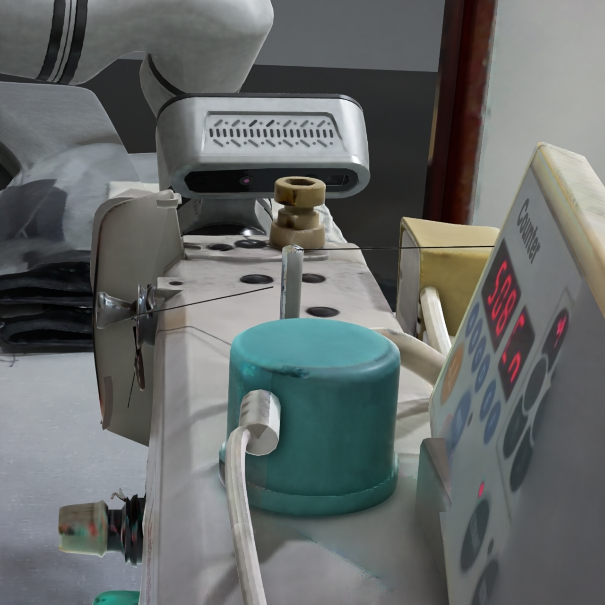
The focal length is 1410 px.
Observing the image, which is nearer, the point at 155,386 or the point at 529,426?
the point at 529,426

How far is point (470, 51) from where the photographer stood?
1.971 meters

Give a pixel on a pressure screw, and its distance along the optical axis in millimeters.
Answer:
[300,219], 511 millimeters

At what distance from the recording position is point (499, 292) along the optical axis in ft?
1.033

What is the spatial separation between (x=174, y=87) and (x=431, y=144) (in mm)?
1401

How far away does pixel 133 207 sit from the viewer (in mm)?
503

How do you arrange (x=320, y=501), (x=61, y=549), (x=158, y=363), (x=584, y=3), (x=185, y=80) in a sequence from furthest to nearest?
1. (x=584, y=3)
2. (x=185, y=80)
3. (x=61, y=549)
4. (x=158, y=363)
5. (x=320, y=501)

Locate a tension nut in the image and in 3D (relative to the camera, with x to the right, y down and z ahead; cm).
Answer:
(107, 305), at (-6.6, 0.1, 47.4)

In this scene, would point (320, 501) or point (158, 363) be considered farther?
point (158, 363)

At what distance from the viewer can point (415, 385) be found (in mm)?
403

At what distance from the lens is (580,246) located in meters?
0.259

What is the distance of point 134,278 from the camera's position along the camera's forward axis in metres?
0.512

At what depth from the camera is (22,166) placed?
140.8cm

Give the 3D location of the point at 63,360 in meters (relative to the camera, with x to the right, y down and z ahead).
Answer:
(-0.171, 0.042, 1.007)

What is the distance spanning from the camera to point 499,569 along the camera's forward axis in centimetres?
23.8

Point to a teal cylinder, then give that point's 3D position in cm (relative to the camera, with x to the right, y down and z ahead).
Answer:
(300, 372), at (0.0, 1.5, 31.2)

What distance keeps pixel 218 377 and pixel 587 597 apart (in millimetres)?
218

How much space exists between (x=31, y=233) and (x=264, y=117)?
21.57 inches

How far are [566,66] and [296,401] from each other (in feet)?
5.820

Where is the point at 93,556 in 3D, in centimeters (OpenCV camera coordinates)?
(-11.0, 13.3, 74.0)
